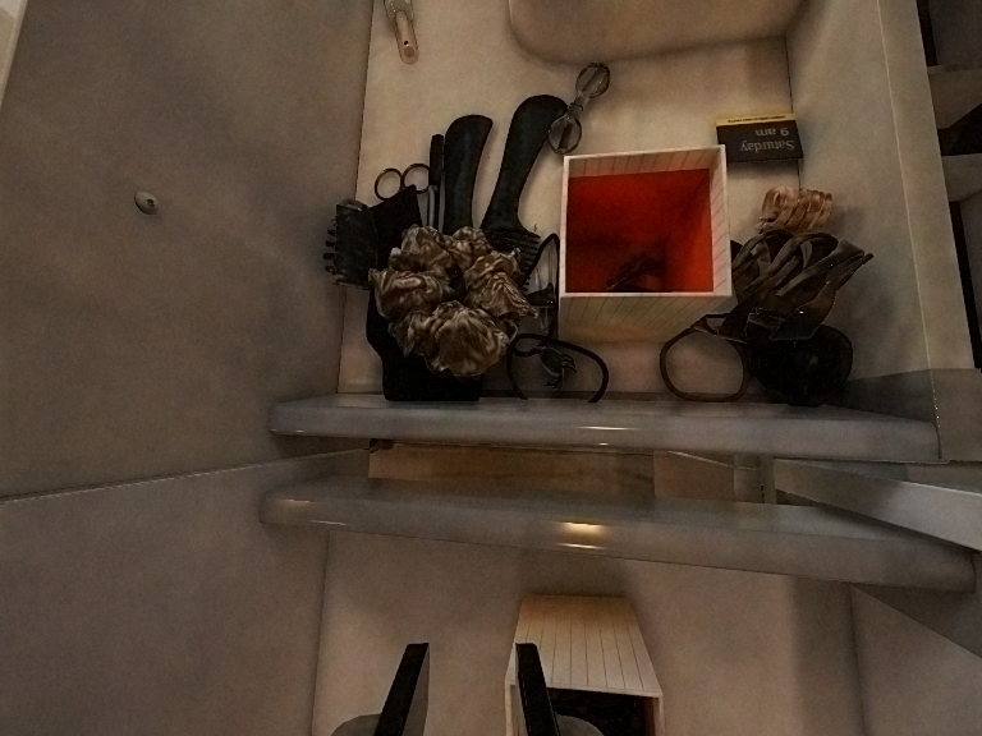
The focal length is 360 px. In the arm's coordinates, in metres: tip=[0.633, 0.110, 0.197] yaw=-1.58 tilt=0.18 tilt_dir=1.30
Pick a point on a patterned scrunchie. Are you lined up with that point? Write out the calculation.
Patterned scrunchie: at (466, 326)
Where the gripper would land: (513, 548)
Error right in the picture ≈ -0.017 m
Error up in the picture ≈ 0.133 m
Picture right, in the arm's axes = (cos(yaw), sin(yaw)) = (cos(-1.58), sin(-1.58)) = (-0.009, -1.000)
Picture up, in the arm's axes = (-sin(yaw), cos(yaw)) = (1.000, -0.009)
Move = error right × picture right + error up × picture up = -0.017 × (-0.009, -1.000) + 0.133 × (1.000, -0.009) = (0.133, 0.016) m
Goal = tip + move = (0.633, 0.110) + (0.133, 0.016) = (0.766, 0.126) m
Length of the move = √(0.133² + 0.016²) = 0.134 m
Lined up (within 0.02 m)? 0.134 ≥ 0.02, so no
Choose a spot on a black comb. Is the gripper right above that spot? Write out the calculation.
Black comb: at (467, 141)
Where the gripper would land: (513, 548)
Error right in the picture ≈ -0.034 m
Error up in the picture ≈ 0.300 m
Picture right, in the arm's axes = (cos(yaw), sin(yaw)) = (cos(-1.58), sin(-1.58)) = (-0.009, -1.000)
Picture up, in the arm's axes = (-sin(yaw), cos(yaw)) = (1.000, -0.009)
Move = error right × picture right + error up × picture up = -0.034 × (-0.009, -1.000) + 0.300 × (1.000, -0.009) = (0.300, 0.031) m
Goal = tip + move = (0.633, 0.110) + (0.300, 0.031) = (0.933, 0.141) m
Length of the move = √(0.300² + 0.031²) = 0.302 m
Lined up (within 0.02 m)? 0.302 ≥ 0.02, so no
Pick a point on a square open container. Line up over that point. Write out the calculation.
Square open container: at (679, 198)
Where the gripper would land: (513, 548)
Error right in the picture ≈ 0.099 m
Error up in the picture ≈ 0.205 m
Picture right, in the arm's axes = (cos(yaw), sin(yaw)) = (cos(-1.58), sin(-1.58)) = (-0.009, -1.000)
Picture up, in the arm's axes = (-sin(yaw), cos(yaw)) = (1.000, -0.009)
Move = error right × picture right + error up × picture up = 0.099 × (-0.009, -1.000) + 0.205 × (1.000, -0.009) = (0.204, -0.101) m
Goal = tip + move = (0.633, 0.110) + (0.204, -0.101) = (0.837, 0.009) m
Length of the move = √(0.204² + (-0.101)²) = 0.228 m
Lined up before moving (within 0.02 m)? 0.228 ≥ 0.02, so no
